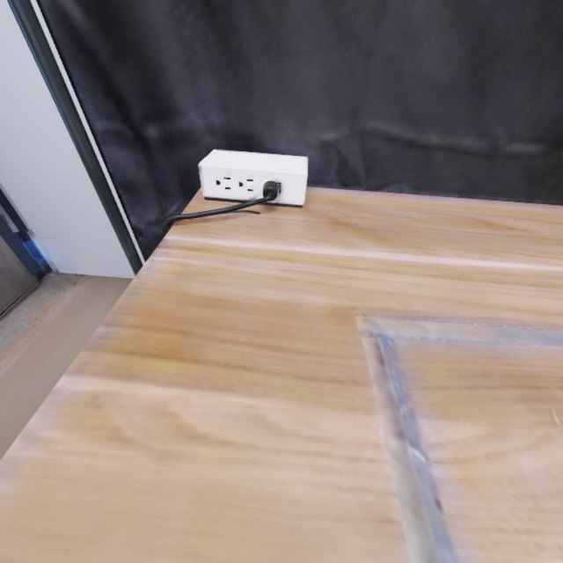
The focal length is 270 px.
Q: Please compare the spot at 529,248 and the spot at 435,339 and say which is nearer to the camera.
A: spot at 435,339
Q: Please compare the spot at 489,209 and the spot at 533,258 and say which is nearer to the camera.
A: spot at 533,258
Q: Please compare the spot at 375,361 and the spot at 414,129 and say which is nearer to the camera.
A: spot at 375,361
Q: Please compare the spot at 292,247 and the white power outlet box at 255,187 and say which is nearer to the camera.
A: spot at 292,247
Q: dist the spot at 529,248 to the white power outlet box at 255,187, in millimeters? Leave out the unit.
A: 340
